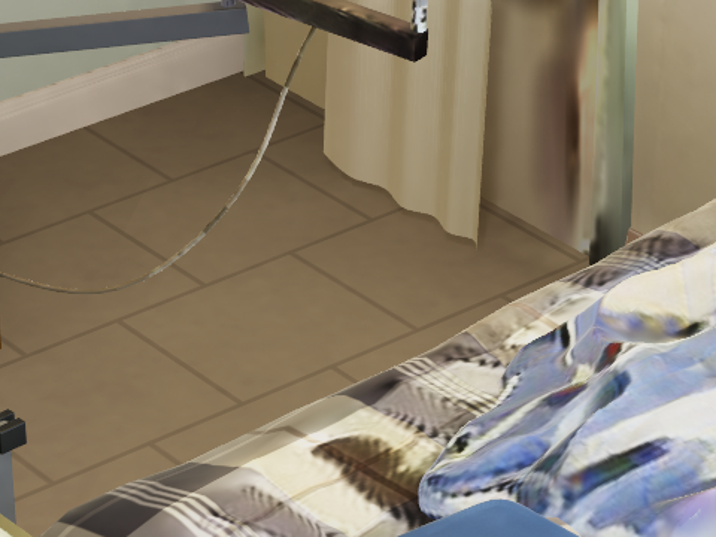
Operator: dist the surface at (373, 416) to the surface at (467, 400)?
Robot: 0.3 ft.
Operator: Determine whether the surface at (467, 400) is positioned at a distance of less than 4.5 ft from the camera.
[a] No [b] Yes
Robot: a
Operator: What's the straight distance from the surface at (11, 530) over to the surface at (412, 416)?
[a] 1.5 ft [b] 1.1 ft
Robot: a
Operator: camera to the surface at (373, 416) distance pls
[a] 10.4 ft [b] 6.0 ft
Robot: a
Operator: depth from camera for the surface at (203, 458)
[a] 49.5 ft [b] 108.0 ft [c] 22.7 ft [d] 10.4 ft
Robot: d
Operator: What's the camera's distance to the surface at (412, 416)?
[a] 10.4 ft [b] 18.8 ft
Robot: a
